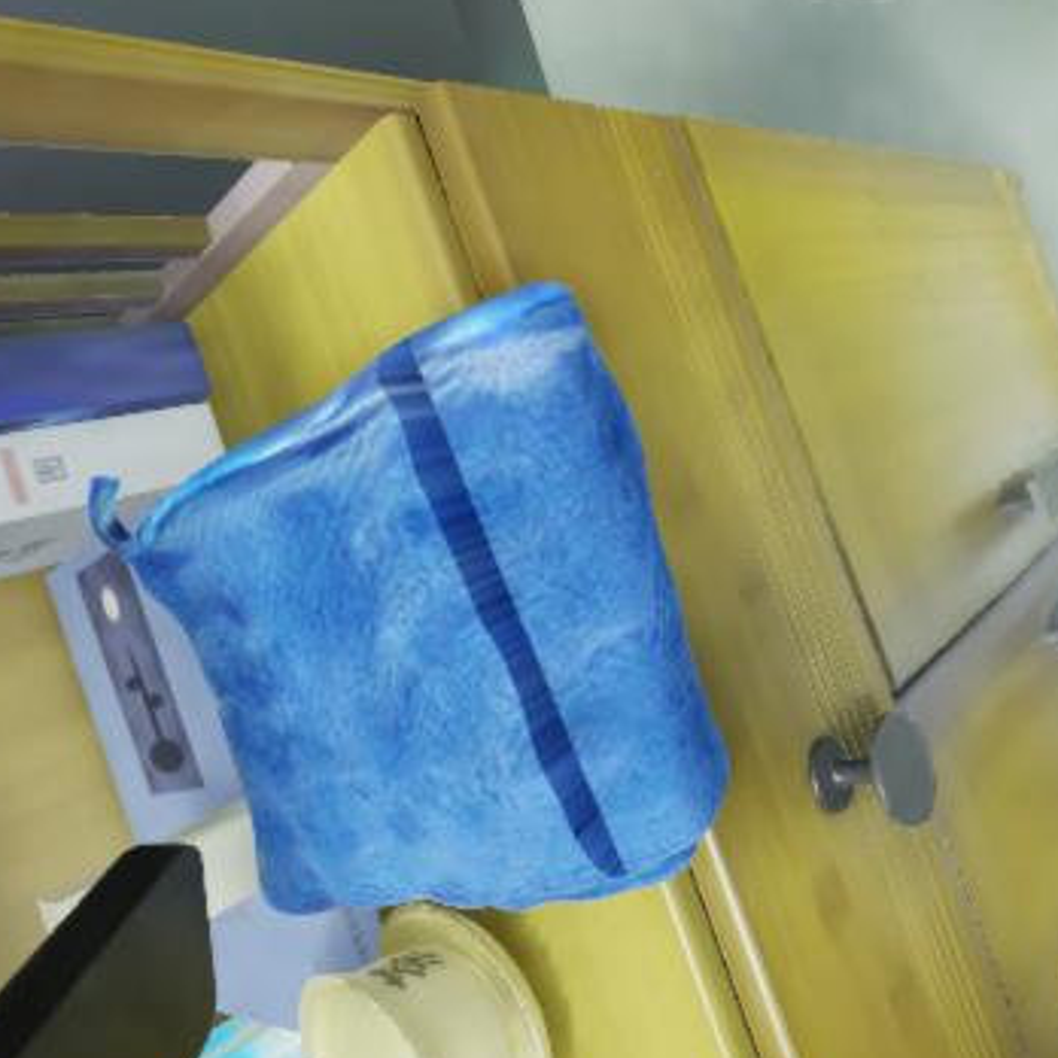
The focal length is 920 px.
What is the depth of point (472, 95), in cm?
32.7
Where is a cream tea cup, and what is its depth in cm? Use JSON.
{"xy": [466, 998], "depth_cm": 34.6}
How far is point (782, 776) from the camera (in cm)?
34.2
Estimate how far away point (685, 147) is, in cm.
42.2
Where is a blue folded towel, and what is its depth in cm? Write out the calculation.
Position in the image: (411, 731)
Endpoints: (326, 395), (558, 902)
Apparent span = sqrt((558 - 326)^2 + (902 - 395)^2) = 558 px
True span ≈ 15.8 cm
Distance from the camera = focal length * true span / apparent span = 920 * 15.8 / 558 = 26.1 cm
